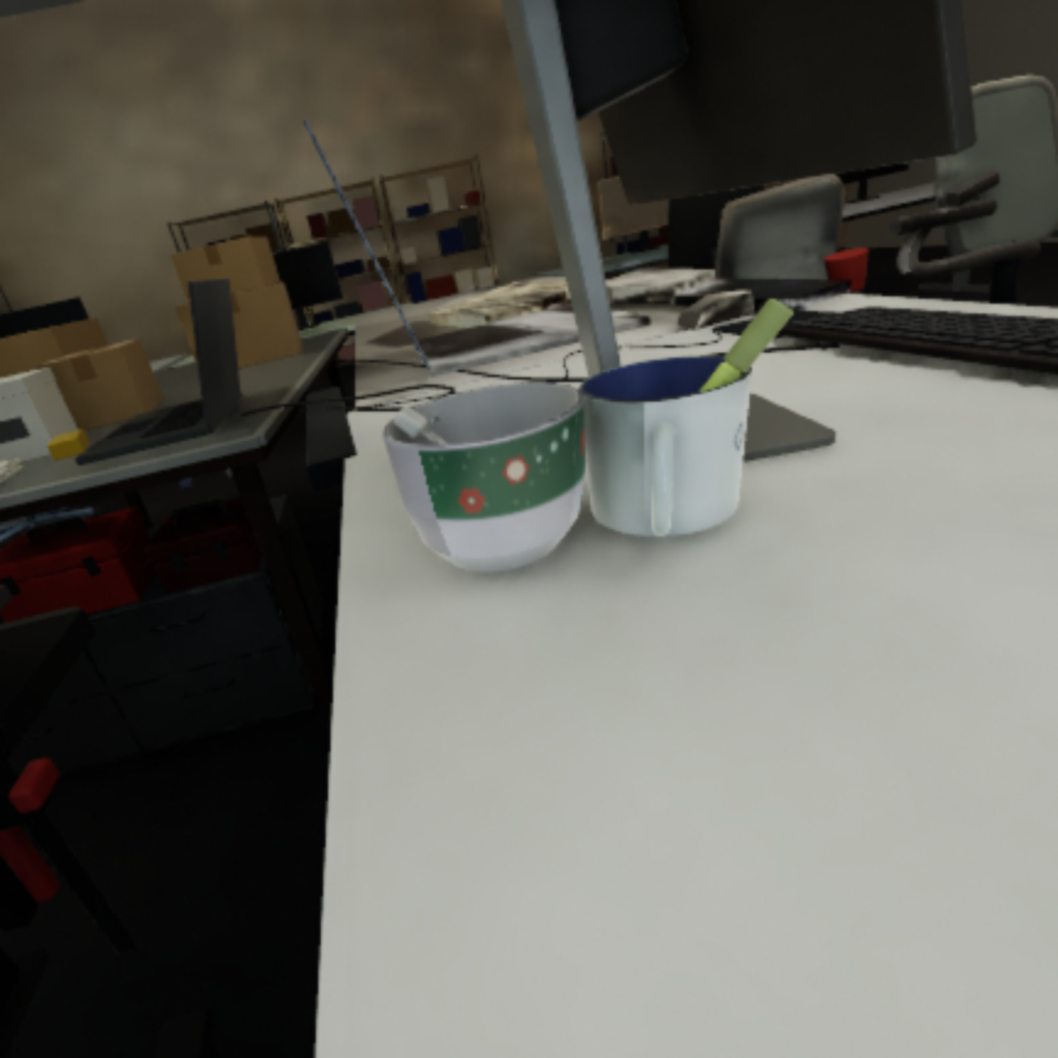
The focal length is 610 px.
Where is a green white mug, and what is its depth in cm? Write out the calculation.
Position in the image: (471, 500)
Opposite edges: (402, 497), (585, 460)
Apparent span = √((585 - 402)² + (497 - 460)²) = 187 px
Actual span ≈ 11.7 cm
Distance = focal length × actual span / apparent span = 610 × 11.7 / 187 = 38.2 cm
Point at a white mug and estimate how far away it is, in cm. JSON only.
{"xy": [650, 444], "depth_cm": 36.3}
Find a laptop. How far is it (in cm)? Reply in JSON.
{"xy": [500, 339], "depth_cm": 116.1}
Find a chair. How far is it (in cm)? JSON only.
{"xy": [1017, 199], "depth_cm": 115.7}
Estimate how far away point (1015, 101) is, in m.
1.088
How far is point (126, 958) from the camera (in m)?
1.107
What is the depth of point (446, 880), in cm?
21.3
